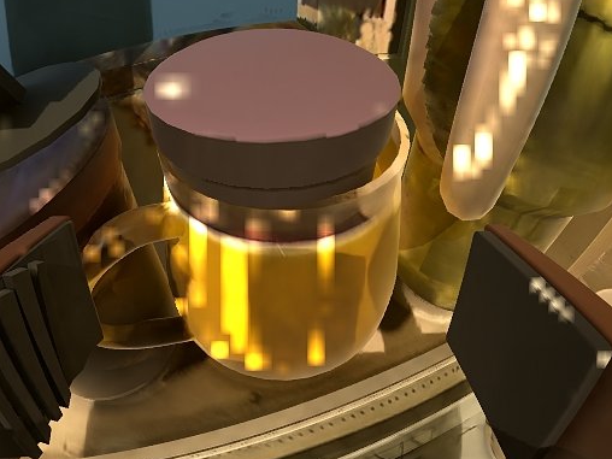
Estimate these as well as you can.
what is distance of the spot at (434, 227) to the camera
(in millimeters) Roughly 142 mm from the viewpoint.
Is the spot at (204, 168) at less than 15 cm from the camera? Yes.
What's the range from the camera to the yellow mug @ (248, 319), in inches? 4.1 in from the camera.
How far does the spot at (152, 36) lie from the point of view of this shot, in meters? I'd estimate 0.136 m.
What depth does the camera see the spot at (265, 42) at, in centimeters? The spot at (265, 42) sits about 8.9 cm away.
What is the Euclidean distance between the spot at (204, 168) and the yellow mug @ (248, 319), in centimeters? Best guess: 5.2 cm.
